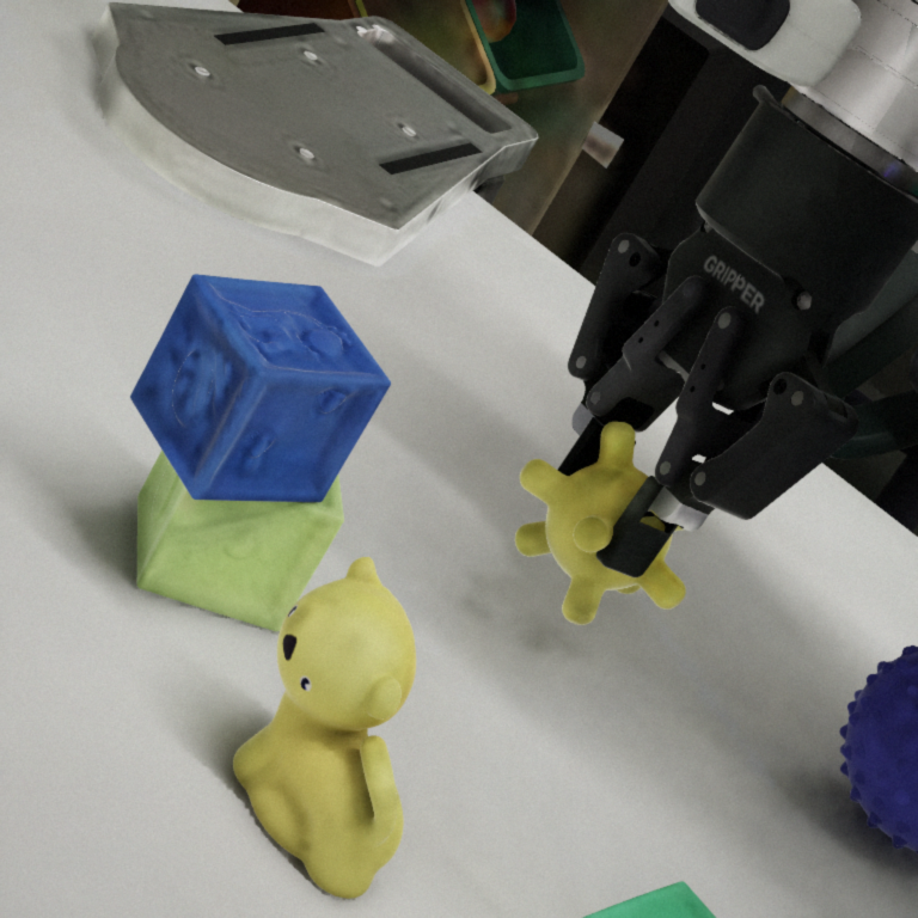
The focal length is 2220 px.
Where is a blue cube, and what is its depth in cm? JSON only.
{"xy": [238, 349], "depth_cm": 70.1}
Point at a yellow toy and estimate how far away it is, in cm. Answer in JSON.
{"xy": [338, 628], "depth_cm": 67.0}
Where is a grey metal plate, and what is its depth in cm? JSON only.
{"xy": [244, 145], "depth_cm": 103.1}
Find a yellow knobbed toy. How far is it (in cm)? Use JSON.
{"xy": [595, 487], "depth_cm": 82.7}
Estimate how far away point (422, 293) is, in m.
1.048
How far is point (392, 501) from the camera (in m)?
0.886
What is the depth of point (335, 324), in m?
0.741
